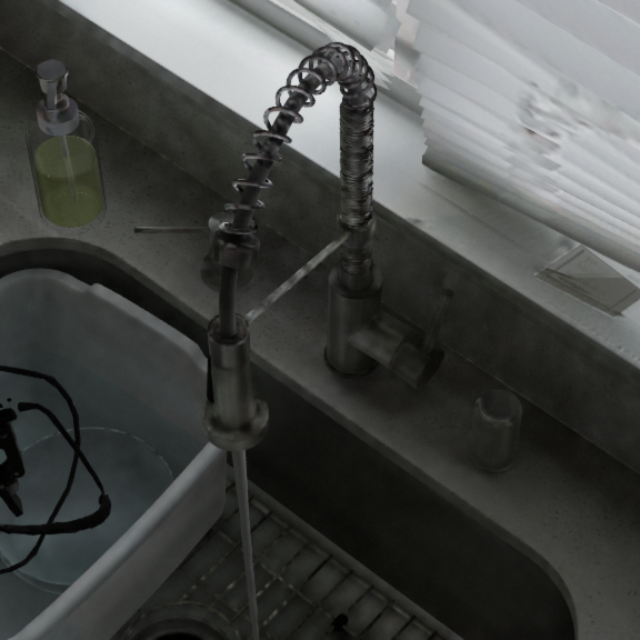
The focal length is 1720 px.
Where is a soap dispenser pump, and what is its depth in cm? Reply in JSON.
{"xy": [55, 122], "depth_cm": 159.1}
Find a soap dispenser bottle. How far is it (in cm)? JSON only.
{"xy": [81, 207], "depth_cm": 166.7}
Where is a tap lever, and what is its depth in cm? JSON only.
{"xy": [416, 353], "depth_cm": 153.2}
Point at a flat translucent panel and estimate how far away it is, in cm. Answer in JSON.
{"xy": [589, 285], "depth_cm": 146.2}
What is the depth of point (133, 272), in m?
1.683
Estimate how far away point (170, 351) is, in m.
1.659
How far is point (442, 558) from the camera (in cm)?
161.8
